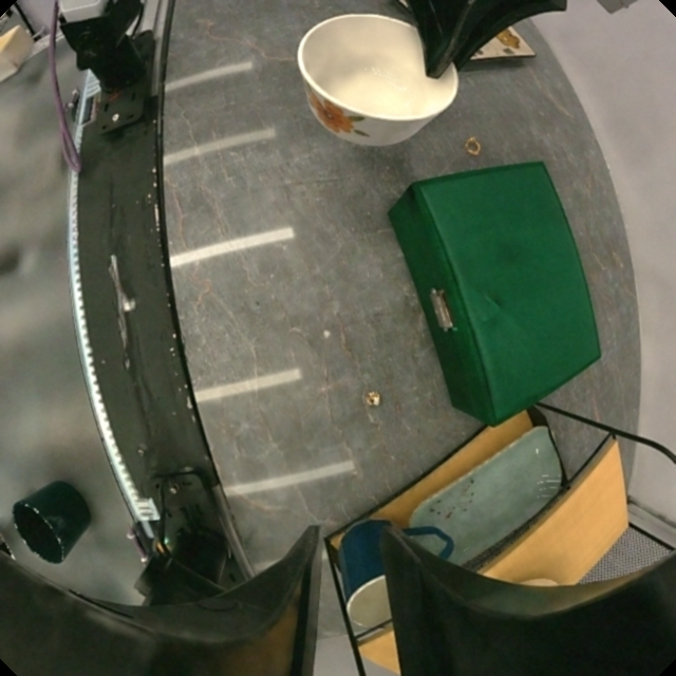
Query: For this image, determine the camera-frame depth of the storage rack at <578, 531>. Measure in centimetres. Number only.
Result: 19.6
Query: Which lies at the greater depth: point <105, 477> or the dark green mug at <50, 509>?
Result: point <105, 477>
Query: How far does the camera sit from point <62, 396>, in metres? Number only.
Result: 0.285
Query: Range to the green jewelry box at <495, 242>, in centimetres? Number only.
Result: 25.3
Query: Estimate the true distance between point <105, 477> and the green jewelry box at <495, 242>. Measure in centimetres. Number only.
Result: 49.9
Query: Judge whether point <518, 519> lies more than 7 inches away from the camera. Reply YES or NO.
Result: YES
